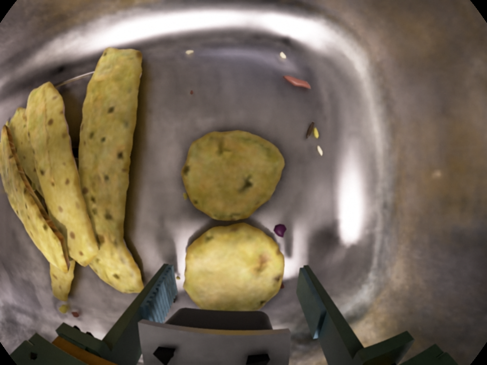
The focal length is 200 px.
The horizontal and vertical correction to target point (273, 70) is 30 mm right and 156 mm up.
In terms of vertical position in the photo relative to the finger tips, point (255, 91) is further up.
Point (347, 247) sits 109 mm from the gripper's fingertips.
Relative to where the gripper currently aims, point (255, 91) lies 15 mm right and 135 mm up.
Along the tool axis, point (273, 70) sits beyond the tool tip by 41 mm.
